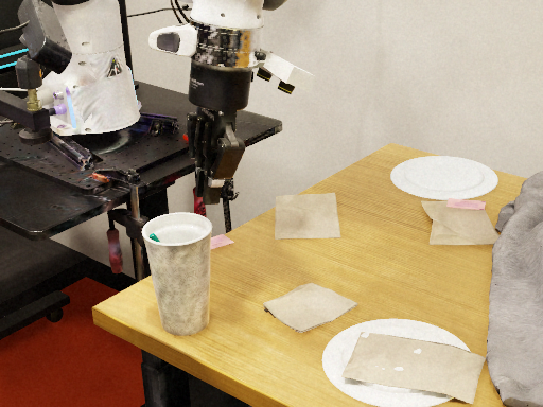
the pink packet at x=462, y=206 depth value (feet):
5.1
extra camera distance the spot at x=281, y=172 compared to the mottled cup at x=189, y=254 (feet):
3.7
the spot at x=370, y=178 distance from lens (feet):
5.5
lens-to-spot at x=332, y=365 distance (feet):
3.8
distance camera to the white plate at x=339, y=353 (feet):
3.8
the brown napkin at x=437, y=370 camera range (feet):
3.7
